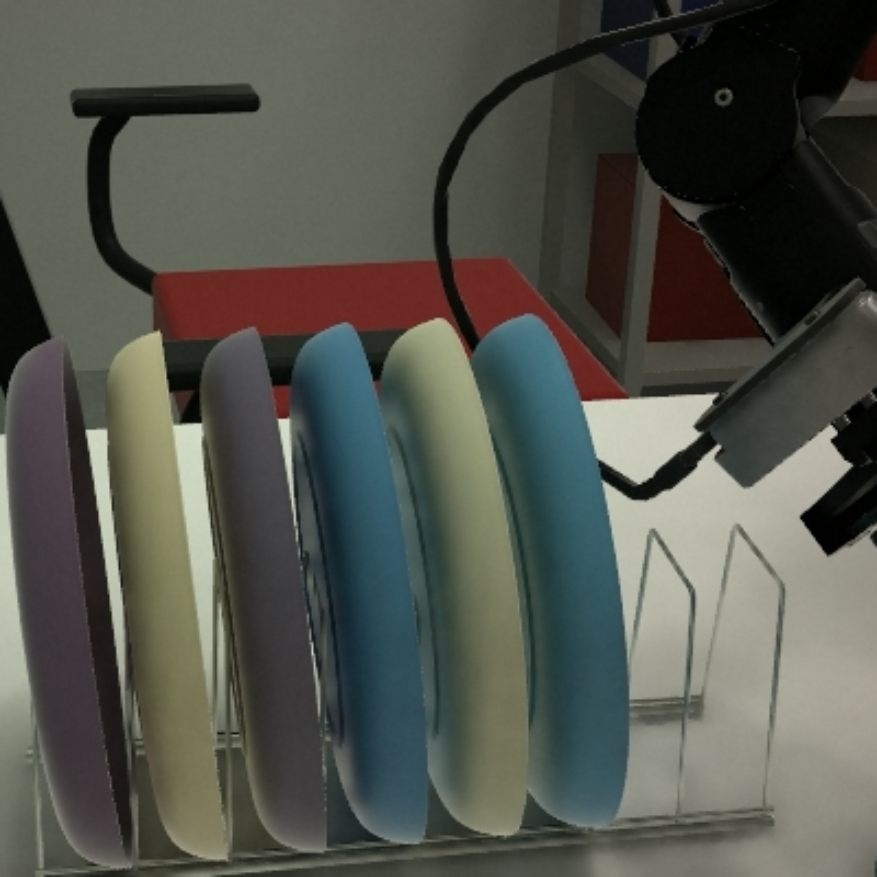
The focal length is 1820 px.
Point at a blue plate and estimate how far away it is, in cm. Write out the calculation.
Pixel: (327, 514)
Opposite edges: (319, 333), (397, 841)
Span in the image = √((397 - 319)² + (841 - 333)²) = 514 px
Actual span ≈ 18.4 cm
Depth = focal length · actual span / span in the image = 1820 · 18.4 / 514 = 65.2 cm
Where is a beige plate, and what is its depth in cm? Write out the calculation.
Pixel: (189, 825)
Opposite edges: (126, 346), (191, 854)
Span in the image = √((191 - 126)² + (854 - 346)²) = 512 px
Actual span ≈ 17.9 cm
Depth = focal length · actual span / span in the image = 1820 · 17.9 / 512 = 63.6 cm
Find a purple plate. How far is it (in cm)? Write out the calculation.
Pixel: (264, 645)
Opposite edges: (227, 338), (295, 848)
Span in the image = √((295 - 227)² + (848 - 338)²) = 515 px
Actual span ≈ 18.2 cm
Depth = focal length · actual span / span in the image = 1820 · 18.2 / 515 = 64.3 cm
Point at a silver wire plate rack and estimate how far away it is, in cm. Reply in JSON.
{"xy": [483, 845], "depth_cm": 69.9}
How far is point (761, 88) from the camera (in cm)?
65.5
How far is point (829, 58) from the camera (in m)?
0.661
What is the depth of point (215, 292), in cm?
221.4
